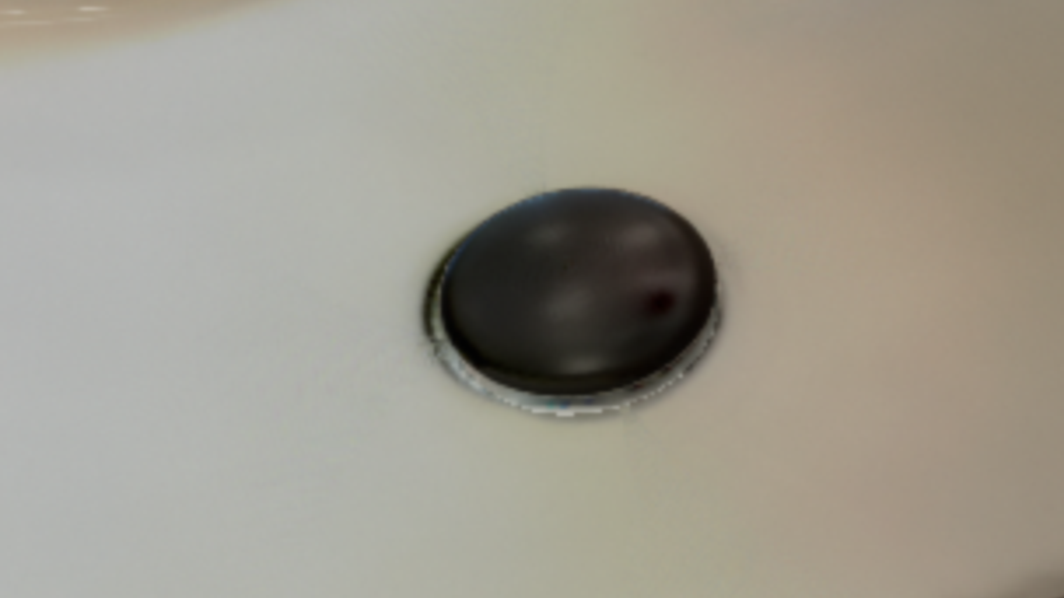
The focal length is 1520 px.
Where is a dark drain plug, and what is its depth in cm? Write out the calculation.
Location: (603, 271)
Opposite edges: (437, 292), (716, 292)
Span in pixels = 716 − 437 = 279 px
Real span ≈ 6.8 cm
Depth = focal length × real span / span in pixels = 1520 × 6.8 / 279 = 37.0 cm
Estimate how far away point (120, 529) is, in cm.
34.3
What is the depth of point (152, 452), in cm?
36.0
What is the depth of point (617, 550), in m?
0.32
